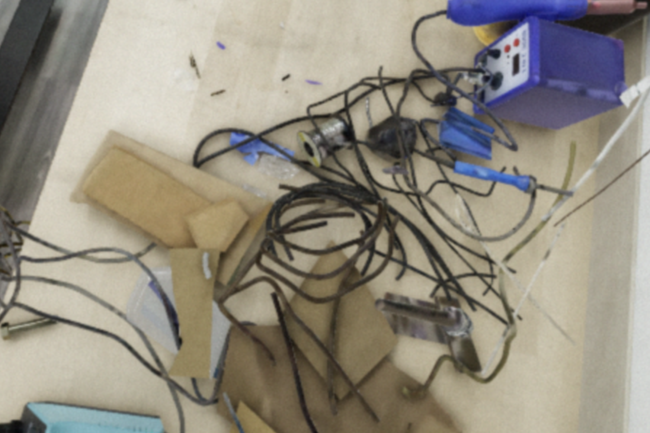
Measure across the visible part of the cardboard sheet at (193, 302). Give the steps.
Real size ≈ 14.1 cm
Opposite edges: (193, 377), (194, 248)
Size in the image = √((194 - 193)² + (377 - 248)²) = 129 px
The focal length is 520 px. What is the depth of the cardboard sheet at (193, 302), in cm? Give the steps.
Depth = focal length × real size / size in the image = 520 × 14.1 / 129 = 56.8 cm
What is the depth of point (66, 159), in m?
0.62
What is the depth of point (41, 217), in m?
0.60
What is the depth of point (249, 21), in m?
0.72
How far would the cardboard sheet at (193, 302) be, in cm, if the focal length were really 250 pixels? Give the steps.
Depth = focal length × real size / size in the image = 250 × 14.1 / 129 = 27.3 cm
